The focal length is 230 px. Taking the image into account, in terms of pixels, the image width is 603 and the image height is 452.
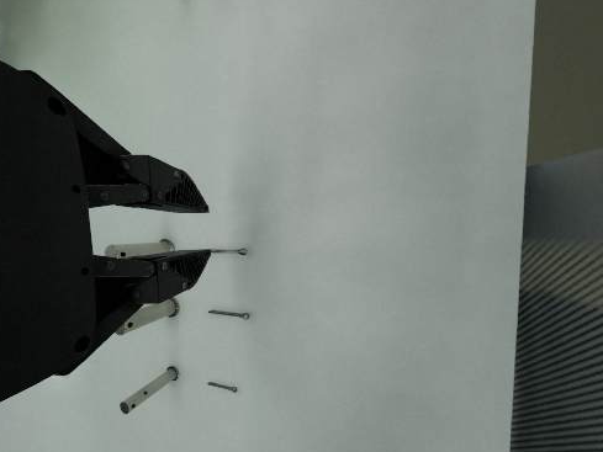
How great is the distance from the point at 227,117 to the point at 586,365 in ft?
1.206

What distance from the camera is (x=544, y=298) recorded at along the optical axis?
19.7 cm

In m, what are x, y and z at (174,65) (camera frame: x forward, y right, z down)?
(0.269, -0.146, -0.174)

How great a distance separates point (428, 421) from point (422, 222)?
17.3cm

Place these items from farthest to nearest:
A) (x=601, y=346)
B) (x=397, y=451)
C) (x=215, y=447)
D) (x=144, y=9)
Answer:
(x=144, y=9) → (x=215, y=447) → (x=397, y=451) → (x=601, y=346)

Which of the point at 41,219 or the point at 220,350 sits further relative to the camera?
the point at 220,350

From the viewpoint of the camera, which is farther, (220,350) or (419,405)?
(220,350)

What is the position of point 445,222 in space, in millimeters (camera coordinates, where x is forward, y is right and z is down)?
(192, 111, 0)

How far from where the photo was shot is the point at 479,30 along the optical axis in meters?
0.194

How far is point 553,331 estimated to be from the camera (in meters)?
0.193

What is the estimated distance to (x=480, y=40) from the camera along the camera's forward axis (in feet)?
0.635

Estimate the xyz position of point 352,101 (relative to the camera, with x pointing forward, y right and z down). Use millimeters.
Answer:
(216, 40, -103)

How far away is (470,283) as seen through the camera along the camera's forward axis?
186mm

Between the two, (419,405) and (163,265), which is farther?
(419,405)

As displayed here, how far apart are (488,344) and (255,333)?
20.5 centimetres

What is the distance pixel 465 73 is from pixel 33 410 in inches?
30.79

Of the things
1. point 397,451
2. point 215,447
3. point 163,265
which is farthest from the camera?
point 215,447

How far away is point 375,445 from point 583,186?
25.9 centimetres

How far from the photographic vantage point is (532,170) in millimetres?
194

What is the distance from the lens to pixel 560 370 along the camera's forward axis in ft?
0.617

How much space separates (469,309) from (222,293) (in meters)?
0.231

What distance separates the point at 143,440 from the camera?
274 millimetres

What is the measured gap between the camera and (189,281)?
0.482 ft
